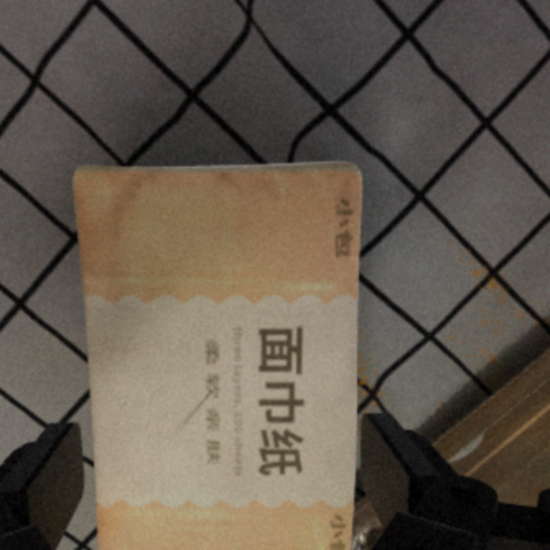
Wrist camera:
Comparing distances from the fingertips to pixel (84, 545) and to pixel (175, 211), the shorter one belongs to pixel (175, 211).
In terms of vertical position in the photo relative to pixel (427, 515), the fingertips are further up.
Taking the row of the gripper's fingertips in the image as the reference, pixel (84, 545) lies below it.
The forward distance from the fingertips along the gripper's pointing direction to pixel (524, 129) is 8.2 cm.
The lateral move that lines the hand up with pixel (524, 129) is 12.2 cm to the right.
